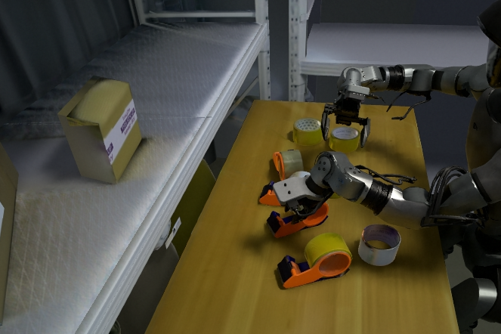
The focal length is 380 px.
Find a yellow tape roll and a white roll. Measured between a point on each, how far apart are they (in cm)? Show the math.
Yellow tape roll: at (343, 140), depth ≈ 115.7 cm
White roll: at (381, 260), depth ≈ 83.1 cm
Gap in the image plane ≈ 33.1 cm
Depth gap = 115.7 - 83.1 = 32.6 cm
Total distance = √(gap in the image plane² + depth gap²) = √(33.1² + 32.6²) = 46.5 cm
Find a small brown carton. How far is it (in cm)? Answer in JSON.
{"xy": [104, 110], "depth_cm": 63.3}
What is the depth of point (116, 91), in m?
0.69
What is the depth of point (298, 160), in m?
1.03
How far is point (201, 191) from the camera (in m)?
1.33
